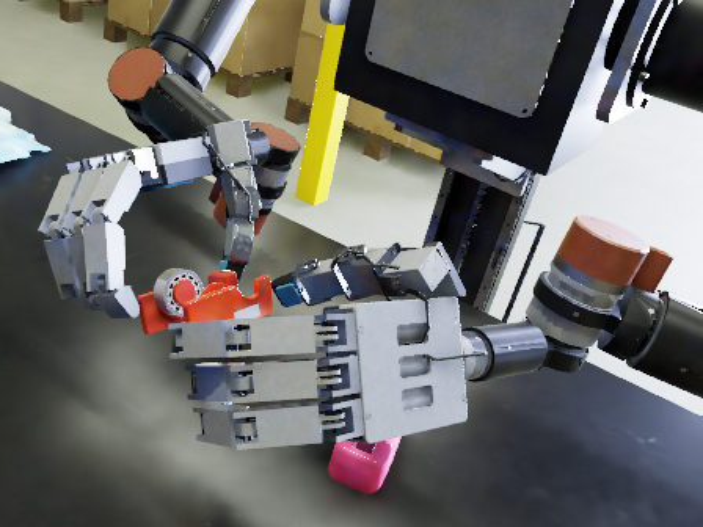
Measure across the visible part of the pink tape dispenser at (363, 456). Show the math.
True size ≈ 5.6 cm
Edge pixels: (334, 445), (389, 467)
Size in pixels = √((389 − 334)² + (467 − 445)²) = 59 px
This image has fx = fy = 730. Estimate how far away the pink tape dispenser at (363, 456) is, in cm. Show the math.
Distance from the camera = focal length × true size / size in pixels = 730 × 5.6 / 59 = 69.3 cm
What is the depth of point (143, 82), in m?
1.001
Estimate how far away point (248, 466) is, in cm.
71.1
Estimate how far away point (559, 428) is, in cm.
84.2
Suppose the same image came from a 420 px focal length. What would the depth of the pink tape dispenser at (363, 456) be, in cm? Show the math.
Distance from the camera = focal length × true size / size in pixels = 420 × 5.6 / 59 = 39.9 cm
